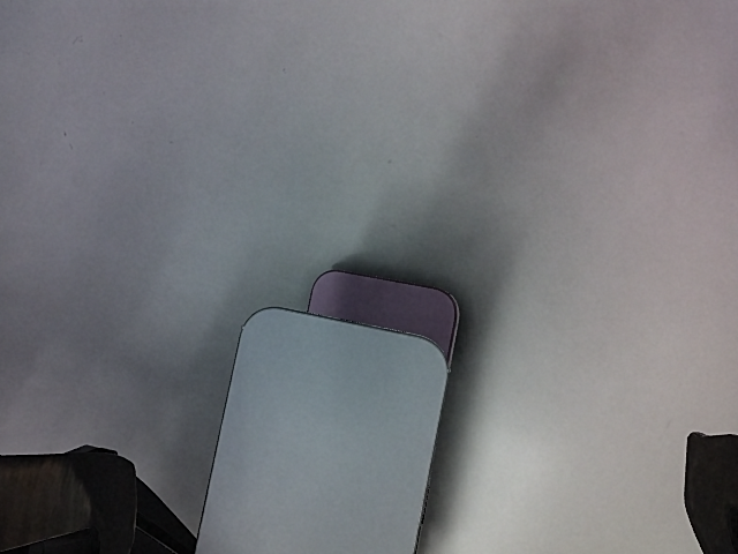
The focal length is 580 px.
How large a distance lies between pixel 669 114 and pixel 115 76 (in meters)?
0.30

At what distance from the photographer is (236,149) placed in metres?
0.32

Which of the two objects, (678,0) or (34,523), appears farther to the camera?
(678,0)

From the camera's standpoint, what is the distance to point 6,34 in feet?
1.21

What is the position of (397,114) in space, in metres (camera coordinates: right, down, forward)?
(0.014, -0.082, 0.291)

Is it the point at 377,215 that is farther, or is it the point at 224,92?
the point at 224,92

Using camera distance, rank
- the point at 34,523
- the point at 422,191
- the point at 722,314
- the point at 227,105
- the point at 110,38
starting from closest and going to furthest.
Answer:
the point at 34,523 < the point at 722,314 < the point at 422,191 < the point at 227,105 < the point at 110,38

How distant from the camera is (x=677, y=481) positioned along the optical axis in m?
0.24

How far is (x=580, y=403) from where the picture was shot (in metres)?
0.26

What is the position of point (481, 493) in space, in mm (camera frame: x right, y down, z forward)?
(51, 99, 264)

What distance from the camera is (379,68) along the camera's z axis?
29.6 centimetres

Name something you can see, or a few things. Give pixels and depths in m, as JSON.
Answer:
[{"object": "phone", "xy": [344, 461], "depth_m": 0.189}]

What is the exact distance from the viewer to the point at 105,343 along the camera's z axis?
32.8cm

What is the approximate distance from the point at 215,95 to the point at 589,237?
212mm

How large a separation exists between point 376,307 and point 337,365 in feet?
0.26

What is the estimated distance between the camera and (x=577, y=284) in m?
0.26

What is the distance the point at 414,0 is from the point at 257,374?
8.23 inches

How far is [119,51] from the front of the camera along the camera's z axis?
0.34 m
